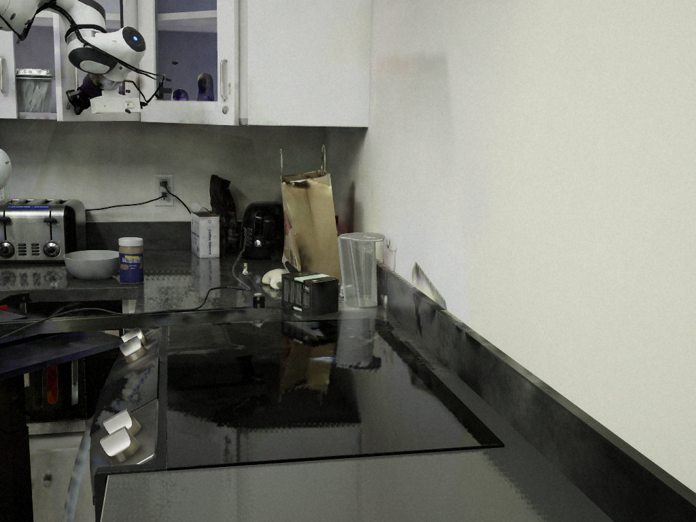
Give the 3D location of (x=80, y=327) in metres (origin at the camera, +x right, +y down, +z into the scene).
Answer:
(-0.518, 0.128, 1.597)

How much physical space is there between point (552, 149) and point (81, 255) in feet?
5.578

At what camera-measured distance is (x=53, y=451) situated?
2406 mm

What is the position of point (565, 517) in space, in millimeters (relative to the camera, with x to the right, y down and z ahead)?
(278, 329, 1056)

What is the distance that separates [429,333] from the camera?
1788mm

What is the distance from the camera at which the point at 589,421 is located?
3.677 ft

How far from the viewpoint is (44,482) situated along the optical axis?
2415mm

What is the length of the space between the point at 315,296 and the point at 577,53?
104.3 cm

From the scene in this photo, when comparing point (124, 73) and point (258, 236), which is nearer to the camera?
point (124, 73)

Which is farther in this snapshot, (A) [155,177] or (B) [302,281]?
(A) [155,177]

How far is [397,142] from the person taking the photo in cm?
208.3

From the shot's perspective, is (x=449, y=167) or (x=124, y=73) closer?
(x=449, y=167)

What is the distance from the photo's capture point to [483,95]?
1512mm

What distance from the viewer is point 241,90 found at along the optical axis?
2.320 metres

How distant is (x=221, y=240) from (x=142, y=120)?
1.739 ft

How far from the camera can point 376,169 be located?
2.299m

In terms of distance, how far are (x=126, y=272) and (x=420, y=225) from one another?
0.926 m
